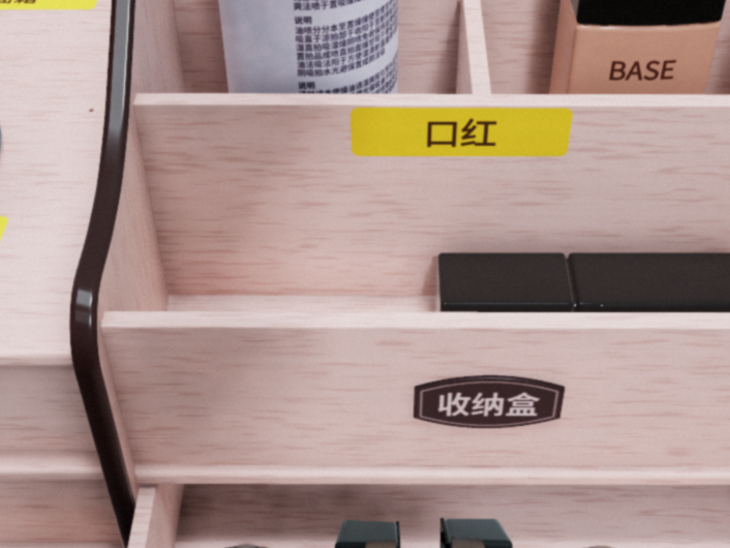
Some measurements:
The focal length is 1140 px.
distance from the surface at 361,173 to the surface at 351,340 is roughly fifty-six millimetres
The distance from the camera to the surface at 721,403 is two hundred forty-one millimetres.
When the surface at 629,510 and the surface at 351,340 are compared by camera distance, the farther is the surface at 629,510.
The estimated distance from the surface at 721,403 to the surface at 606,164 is sixty-three millimetres.
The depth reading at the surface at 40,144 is two hundred eighty-one millimetres.
